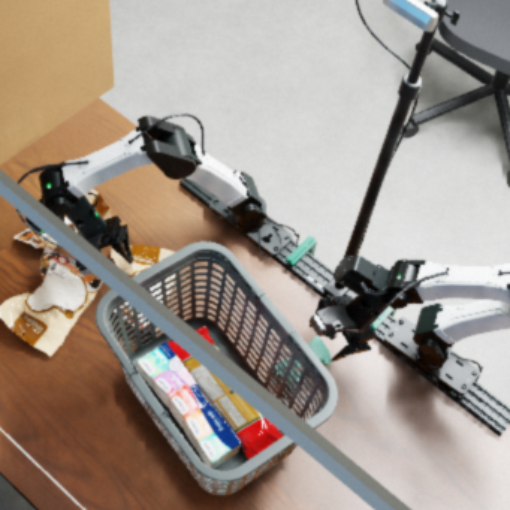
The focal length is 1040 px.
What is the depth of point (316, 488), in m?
2.074
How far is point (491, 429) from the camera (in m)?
2.136
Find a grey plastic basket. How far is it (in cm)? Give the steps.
Position in the image: (163, 271)
Edge pixels: (170, 255), (337, 394)
Apparent size = √((337 - 170)² + (394 - 255)²) = 217 px
Actual size ≈ 41.6 cm
Depth = focal length × actual size / apparent size = 1040 × 41.6 / 217 = 199.4 cm
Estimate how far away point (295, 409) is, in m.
2.063
